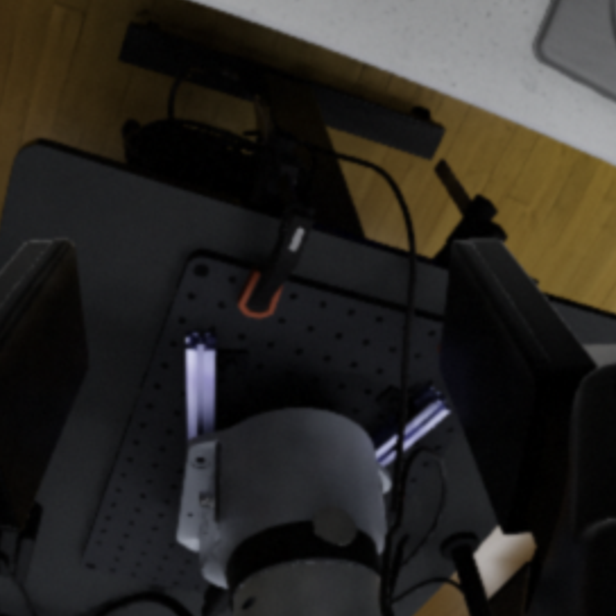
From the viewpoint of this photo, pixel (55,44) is 115.2 centimeters away.
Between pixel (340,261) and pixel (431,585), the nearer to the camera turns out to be pixel (340,261).
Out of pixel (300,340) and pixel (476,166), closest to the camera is pixel (300,340).
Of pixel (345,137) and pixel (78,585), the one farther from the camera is pixel (345,137).
